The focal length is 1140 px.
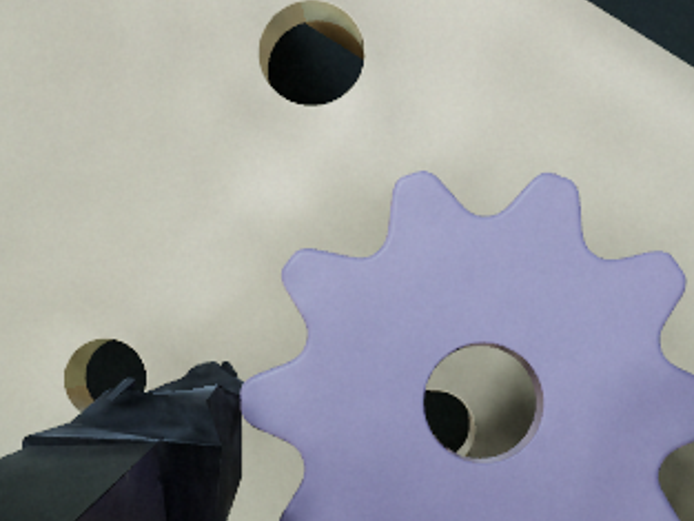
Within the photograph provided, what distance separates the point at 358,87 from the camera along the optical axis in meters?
0.175

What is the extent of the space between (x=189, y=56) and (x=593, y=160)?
0.209 ft

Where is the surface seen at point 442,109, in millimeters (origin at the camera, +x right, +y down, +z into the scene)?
(15, -23, 174)

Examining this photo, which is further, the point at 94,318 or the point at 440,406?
the point at 440,406

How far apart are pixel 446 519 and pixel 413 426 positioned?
0.011 meters

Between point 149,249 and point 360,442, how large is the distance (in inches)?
2.47

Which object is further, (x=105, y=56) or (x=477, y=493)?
(x=105, y=56)

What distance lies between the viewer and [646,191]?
6.78 inches

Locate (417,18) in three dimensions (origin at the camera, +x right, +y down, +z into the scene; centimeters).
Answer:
(1.1, -3.7, 17.5)

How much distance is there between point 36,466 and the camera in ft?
0.319

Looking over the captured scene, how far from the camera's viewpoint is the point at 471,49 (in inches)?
6.88

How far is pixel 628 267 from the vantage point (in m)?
0.126

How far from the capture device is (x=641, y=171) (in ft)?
0.565

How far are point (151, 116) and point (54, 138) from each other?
0.015 meters

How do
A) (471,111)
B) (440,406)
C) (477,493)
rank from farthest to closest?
(440,406) > (471,111) > (477,493)

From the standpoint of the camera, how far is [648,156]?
6.79 inches

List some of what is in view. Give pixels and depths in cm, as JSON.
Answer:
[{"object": "purple gear", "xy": [355, 484], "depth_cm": 12.5}]

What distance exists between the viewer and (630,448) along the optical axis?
12.3cm
